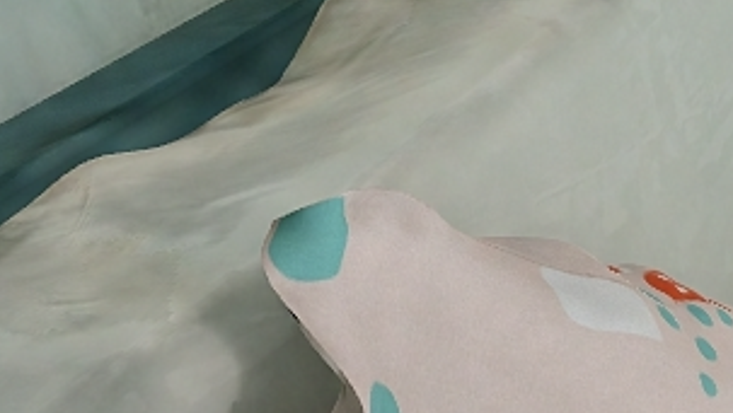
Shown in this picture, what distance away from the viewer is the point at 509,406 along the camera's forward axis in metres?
0.31

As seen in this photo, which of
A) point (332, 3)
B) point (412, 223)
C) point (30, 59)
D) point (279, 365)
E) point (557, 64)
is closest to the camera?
point (412, 223)

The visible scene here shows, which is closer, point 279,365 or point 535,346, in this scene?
point 535,346

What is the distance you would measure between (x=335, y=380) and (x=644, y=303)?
5.32 inches

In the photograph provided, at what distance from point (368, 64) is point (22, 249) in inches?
9.84

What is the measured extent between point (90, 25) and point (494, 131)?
447mm

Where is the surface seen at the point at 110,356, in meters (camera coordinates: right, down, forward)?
(-0.100, 0.058, 0.338)

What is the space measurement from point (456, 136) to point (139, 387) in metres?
0.21

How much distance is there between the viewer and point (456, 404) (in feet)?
0.99

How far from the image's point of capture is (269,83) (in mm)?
638

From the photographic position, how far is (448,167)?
17.20 inches

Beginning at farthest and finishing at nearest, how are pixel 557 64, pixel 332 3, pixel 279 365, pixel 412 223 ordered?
1. pixel 332 3
2. pixel 557 64
3. pixel 279 365
4. pixel 412 223

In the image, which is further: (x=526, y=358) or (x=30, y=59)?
(x=30, y=59)

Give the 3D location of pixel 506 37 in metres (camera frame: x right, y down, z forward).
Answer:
(0.084, -0.102, 0.533)

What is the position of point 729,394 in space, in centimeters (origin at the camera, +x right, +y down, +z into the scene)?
(15.2, 7.9, 36.8)

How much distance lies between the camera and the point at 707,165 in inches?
24.91

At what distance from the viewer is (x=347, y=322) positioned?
0.28m

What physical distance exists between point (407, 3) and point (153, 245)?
29.7 centimetres

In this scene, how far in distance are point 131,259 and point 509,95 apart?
0.709 ft

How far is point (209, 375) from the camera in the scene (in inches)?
13.39

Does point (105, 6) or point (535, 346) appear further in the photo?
point (105, 6)

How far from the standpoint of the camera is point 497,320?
309mm

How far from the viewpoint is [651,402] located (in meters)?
0.33
